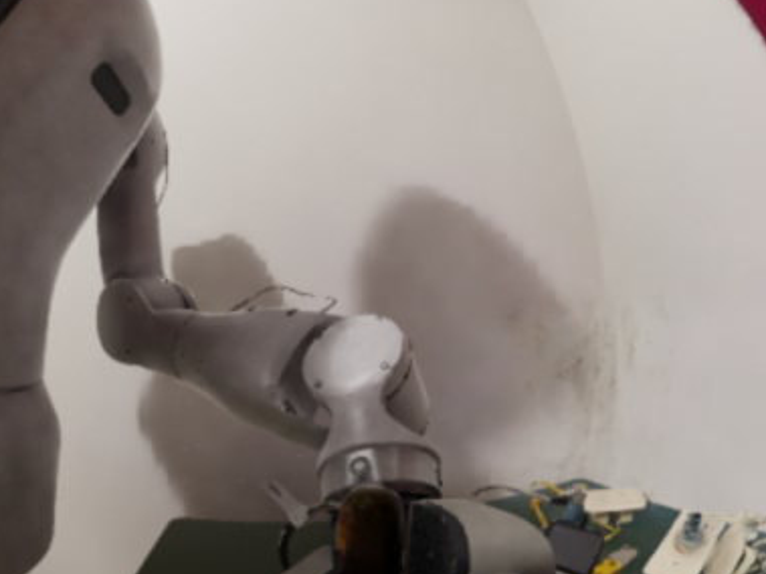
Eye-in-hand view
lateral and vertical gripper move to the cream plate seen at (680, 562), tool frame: Right by 35.8 centimeters, down by 19.6 centimeters
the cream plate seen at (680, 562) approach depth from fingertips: 15.9 centimeters
